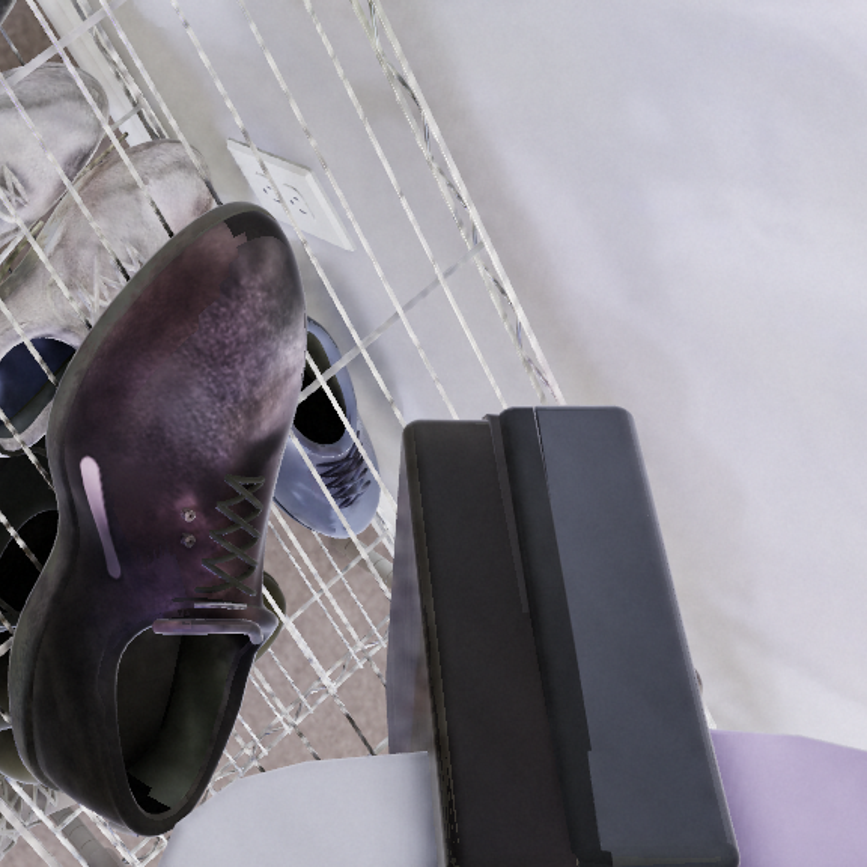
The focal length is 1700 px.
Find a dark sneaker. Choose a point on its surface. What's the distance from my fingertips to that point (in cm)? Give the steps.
Where the fingertips would meet: at (508, 525), depth ≈ 10.4 cm
Dark sneaker: at (161, 495), depth ≈ 81.1 cm
Ahead = object depth - fingertip depth = 81.1 - 10.4 = 70.7 cm
Right of the fingertips ≈ -9.9 cm
Down from the fingertips ≈ 2.4 cm
Total distance = √(ahead² + right² + down²) = √(70.7² + (-9.9)² + 2.4²) = 71.4 cm
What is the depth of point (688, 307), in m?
0.90
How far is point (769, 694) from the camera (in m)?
1.22
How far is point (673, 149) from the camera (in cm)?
80.2
